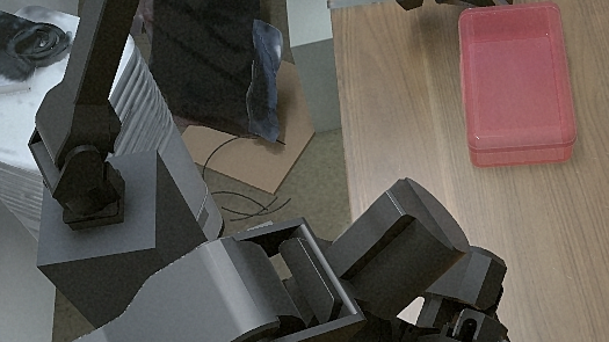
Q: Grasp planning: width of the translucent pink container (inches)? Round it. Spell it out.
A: Five inches
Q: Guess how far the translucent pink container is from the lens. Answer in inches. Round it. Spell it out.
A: Forty-one inches
